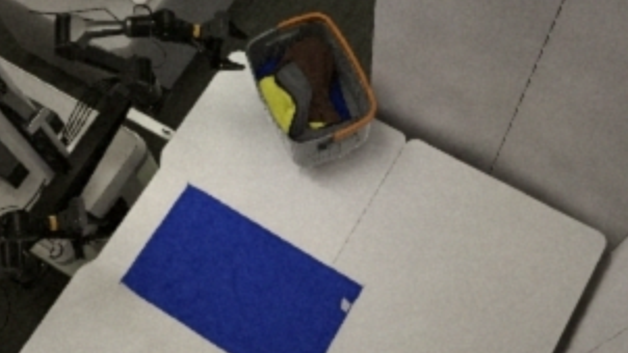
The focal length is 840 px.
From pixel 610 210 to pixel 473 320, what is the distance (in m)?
0.450

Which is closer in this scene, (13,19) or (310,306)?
(310,306)

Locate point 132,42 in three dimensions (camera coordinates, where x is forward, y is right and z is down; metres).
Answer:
(2.818, -0.620, -0.457)

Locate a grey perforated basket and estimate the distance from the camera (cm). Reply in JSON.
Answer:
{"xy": [315, 152], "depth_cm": 228.4}

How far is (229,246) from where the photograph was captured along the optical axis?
7.563 feet

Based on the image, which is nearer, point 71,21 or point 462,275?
point 71,21

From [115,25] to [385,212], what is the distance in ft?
2.895

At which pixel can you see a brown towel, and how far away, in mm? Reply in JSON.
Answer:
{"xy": [325, 113], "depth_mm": 2329}

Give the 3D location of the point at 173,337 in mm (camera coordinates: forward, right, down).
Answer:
(2220, -374, 430)

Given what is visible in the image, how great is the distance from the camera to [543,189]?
2.330 meters

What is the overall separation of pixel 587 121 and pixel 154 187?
1177 millimetres

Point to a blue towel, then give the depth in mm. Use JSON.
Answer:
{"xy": [285, 312], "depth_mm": 2232}

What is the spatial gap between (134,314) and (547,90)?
1209 mm

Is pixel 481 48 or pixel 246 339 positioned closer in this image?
pixel 481 48

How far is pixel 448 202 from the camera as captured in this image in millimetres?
2332

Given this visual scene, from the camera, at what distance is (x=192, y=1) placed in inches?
120.19

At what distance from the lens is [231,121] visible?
96.37 inches

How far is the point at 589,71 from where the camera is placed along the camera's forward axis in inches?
69.27

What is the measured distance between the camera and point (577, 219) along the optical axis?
234.6cm

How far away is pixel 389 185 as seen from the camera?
2356 millimetres
